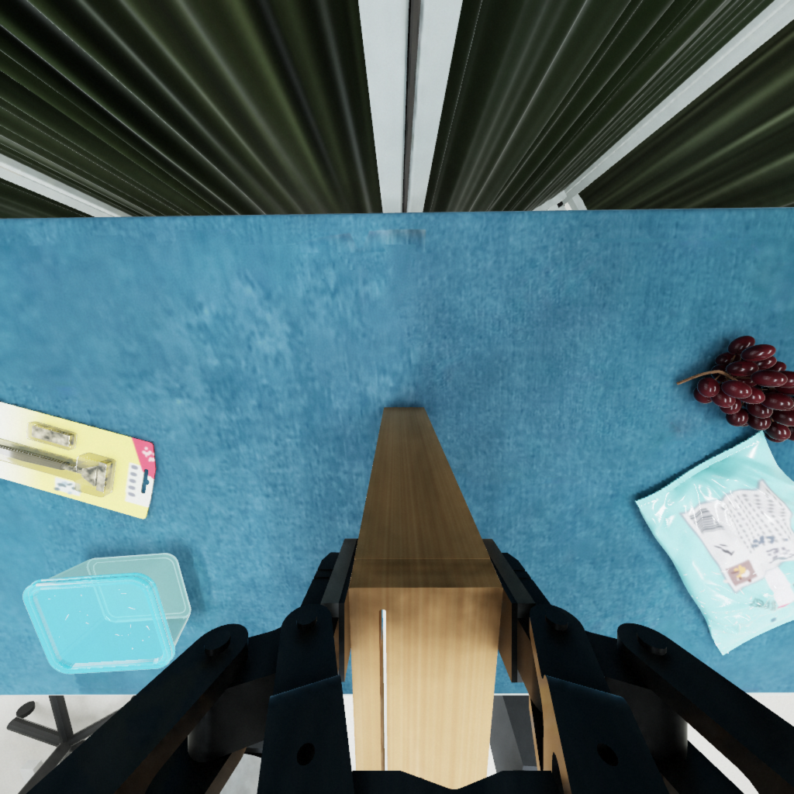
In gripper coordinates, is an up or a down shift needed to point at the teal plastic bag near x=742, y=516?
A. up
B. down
B
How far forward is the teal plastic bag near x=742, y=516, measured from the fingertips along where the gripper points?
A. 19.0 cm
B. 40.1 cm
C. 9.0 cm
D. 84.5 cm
A
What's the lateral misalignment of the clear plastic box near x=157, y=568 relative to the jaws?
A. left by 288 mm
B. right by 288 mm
A
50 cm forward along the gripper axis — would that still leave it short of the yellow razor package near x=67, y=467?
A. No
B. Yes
A
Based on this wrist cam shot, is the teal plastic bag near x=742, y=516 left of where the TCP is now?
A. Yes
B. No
B
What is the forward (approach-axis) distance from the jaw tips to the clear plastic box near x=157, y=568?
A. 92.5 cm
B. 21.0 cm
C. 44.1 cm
B
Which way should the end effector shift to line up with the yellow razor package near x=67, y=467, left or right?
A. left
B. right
A
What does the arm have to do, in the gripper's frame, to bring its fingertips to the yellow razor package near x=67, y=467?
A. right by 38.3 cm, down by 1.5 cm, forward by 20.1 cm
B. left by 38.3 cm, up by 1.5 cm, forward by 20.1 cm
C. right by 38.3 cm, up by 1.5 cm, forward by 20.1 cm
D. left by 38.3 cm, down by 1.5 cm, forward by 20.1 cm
D
